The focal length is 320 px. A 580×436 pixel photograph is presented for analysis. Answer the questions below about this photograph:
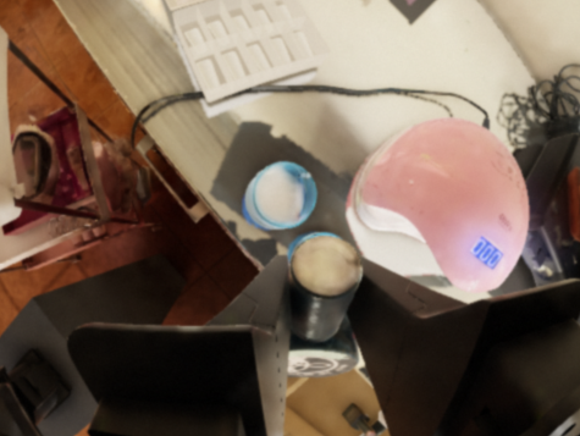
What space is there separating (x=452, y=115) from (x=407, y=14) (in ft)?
0.530

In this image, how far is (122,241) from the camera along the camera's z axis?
3.363 ft

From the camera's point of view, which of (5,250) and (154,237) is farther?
(154,237)

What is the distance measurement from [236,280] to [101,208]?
711 millimetres

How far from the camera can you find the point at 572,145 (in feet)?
1.119

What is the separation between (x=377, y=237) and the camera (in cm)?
33.3

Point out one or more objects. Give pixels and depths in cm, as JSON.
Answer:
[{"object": "pink nail curing lamp", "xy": [473, 205], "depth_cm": 24.4}, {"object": "orange wooden sailing boat", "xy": [578, 232], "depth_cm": 30.6}, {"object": "white trolley", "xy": [60, 246], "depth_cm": 67.9}, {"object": "blue gel jar", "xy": [290, 200], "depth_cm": 26.2}]

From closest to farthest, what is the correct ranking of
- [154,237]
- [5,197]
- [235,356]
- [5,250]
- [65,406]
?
[235,356], [5,197], [65,406], [5,250], [154,237]

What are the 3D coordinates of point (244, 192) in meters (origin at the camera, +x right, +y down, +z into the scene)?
(-0.044, -0.025, 0.303)

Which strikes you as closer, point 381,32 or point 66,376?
point 66,376

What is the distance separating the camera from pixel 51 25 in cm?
96.2

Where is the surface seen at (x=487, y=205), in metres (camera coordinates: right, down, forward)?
(0.175, -0.011, 0.242)

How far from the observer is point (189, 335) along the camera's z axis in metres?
0.035

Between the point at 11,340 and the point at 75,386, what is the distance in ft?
0.298

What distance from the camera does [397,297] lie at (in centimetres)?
6.9

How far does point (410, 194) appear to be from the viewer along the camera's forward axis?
268mm

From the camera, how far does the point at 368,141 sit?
1.103ft

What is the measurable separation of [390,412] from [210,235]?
1.075 m
